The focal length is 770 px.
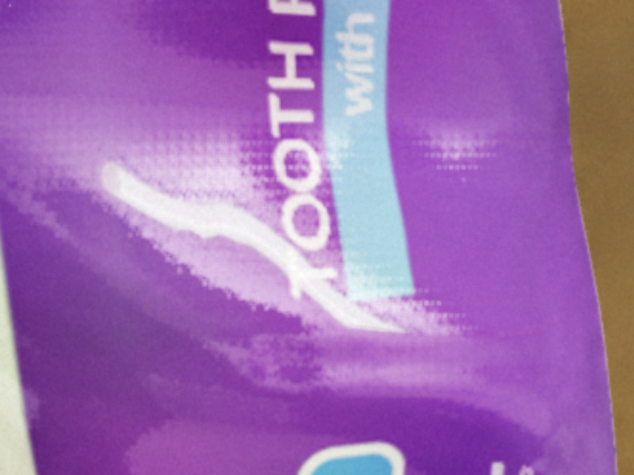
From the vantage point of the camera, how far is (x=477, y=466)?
59 millimetres

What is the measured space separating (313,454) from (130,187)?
0.91 inches

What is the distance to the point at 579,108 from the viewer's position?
0.199m

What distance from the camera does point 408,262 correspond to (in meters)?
0.059

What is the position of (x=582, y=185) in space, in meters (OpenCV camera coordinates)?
(0.071, -0.014, 0.201)

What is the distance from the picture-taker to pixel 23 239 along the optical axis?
5.2 centimetres

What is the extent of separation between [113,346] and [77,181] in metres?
0.011

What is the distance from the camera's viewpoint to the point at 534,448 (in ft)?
0.194

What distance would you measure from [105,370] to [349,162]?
23mm

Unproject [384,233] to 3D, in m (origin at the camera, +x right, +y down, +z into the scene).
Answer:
(0.005, 0.000, 0.059)

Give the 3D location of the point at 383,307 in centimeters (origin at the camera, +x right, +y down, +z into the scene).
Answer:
(0.5, 0.5, 5.7)

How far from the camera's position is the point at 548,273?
0.062m

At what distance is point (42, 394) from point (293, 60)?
0.029 meters

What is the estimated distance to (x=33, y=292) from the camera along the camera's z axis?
0.173 ft

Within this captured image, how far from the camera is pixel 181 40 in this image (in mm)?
54

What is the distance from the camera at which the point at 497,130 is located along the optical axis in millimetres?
63
